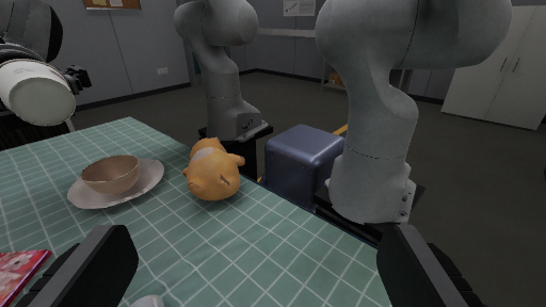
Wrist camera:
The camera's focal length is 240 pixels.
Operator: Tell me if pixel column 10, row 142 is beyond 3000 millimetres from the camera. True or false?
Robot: False.
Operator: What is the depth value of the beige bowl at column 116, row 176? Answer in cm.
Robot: 60.7 centimetres, roughly.
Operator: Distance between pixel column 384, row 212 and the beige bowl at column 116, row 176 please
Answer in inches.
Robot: Straight line: 24.7 inches.
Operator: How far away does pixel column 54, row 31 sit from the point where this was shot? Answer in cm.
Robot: Estimated at 44.3 centimetres.
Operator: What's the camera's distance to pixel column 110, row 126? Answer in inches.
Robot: Close to 36.3 inches.
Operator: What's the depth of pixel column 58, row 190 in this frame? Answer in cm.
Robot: Close to 58.4 centimetres.
